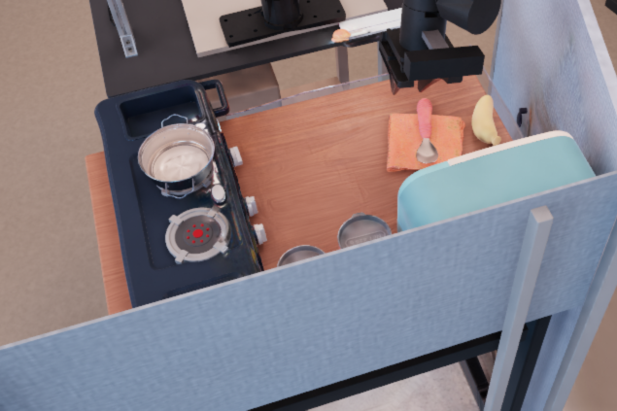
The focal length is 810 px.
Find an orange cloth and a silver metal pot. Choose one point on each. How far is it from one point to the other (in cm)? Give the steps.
Orange cloth: pixel (404, 150), depth ~ 114.7 cm
Silver metal pot: pixel (188, 167), depth ~ 108.2 cm
Offset in the image plane ~ 29.4 cm
Depth offset = 114.7 - 108.2 = 6.5 cm
Total distance = sqrt(offset in the image plane**2 + depth offset**2) = sqrt(29.4**2 + 6.5**2) = 30.1 cm
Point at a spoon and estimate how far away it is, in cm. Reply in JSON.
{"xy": [427, 156], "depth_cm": 113.8}
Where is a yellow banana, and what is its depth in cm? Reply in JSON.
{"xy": [482, 128], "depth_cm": 114.0}
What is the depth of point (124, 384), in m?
0.884
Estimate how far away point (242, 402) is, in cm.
101.2
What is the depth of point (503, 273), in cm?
96.7
